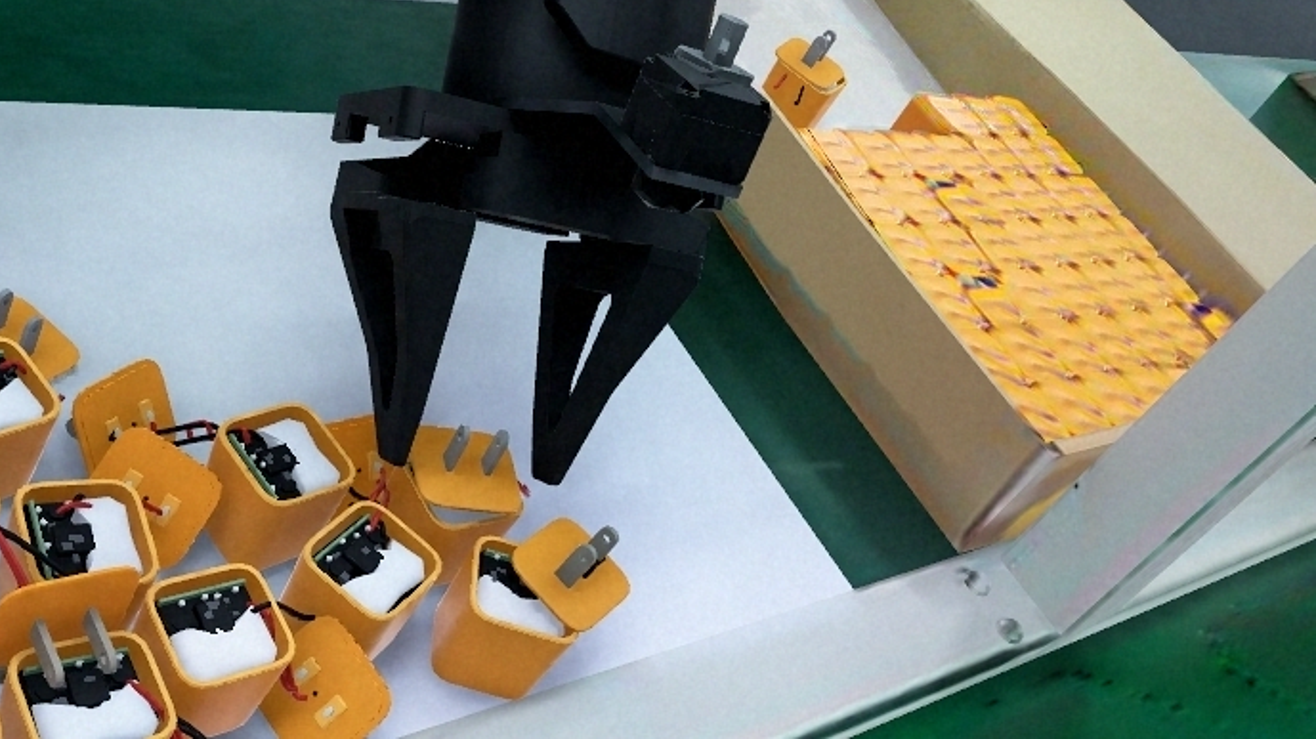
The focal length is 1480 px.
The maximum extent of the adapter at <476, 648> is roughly 60 millimetres.
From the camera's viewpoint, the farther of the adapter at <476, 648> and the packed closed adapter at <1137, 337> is the packed closed adapter.
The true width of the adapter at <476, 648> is 39 millimetres.
